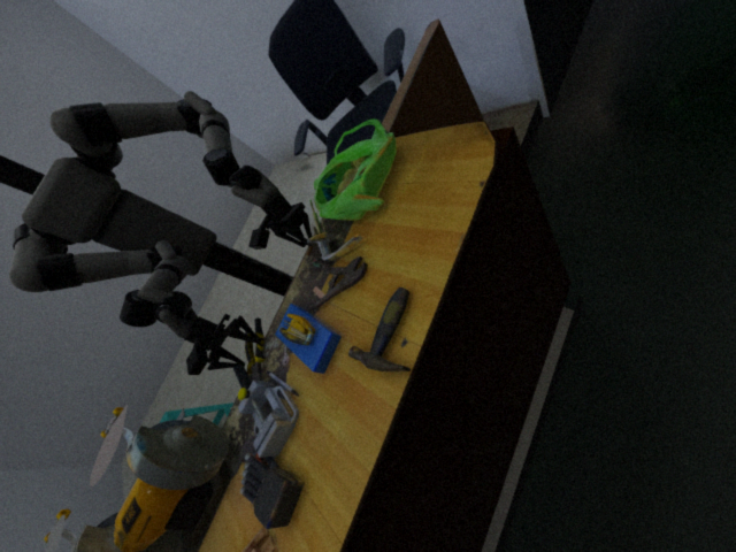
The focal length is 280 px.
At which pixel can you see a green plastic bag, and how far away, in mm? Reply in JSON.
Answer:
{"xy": [324, 200], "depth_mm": 712}

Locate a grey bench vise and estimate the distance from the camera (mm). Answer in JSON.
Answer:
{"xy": [275, 427], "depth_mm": 508}

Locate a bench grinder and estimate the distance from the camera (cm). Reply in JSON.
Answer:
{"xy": [177, 484], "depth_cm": 49.7}

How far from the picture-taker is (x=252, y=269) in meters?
1.218

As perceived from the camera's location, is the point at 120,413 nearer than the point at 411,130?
Yes

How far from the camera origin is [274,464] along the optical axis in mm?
507

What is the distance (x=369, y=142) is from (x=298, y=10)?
1.177m

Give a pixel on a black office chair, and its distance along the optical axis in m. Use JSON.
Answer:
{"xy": [313, 70], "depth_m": 1.482}

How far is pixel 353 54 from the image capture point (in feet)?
4.580

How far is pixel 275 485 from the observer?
0.454m

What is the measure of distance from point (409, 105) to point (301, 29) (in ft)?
3.133

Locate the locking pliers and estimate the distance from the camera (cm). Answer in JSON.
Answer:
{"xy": [353, 275], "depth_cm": 57.2}

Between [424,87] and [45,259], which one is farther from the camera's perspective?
[424,87]

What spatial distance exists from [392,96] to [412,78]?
0.599 meters

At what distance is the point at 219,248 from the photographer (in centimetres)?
109.8

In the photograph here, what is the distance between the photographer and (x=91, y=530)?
0.533m

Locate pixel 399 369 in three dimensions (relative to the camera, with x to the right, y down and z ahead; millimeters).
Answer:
(47, 138, 415)

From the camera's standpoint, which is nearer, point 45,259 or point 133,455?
point 133,455

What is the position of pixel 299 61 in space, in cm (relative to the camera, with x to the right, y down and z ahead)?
(-35.2, -110.2, 144.9)

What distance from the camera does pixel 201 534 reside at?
583 mm

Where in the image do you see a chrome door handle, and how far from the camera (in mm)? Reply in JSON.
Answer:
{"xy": [327, 237], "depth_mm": 645}

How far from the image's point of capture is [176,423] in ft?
1.995

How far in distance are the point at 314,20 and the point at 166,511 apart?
6.004 feet
